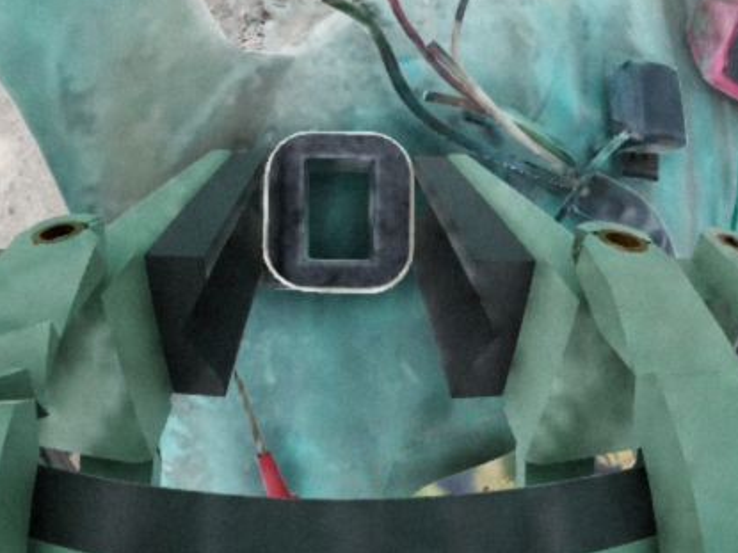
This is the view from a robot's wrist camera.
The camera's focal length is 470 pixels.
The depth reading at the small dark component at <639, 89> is 4.2 inches.
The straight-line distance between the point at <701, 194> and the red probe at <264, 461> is 6.0 inches.
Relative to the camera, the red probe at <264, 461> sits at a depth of 4.3 inches.
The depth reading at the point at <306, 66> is 4.4 inches.
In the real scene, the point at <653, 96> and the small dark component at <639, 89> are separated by 0.2 inches, point to point.
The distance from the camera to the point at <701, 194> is 4.9 inches.
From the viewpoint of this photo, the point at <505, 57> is 4.6 inches away.
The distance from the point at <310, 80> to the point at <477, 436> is 4.2 inches.
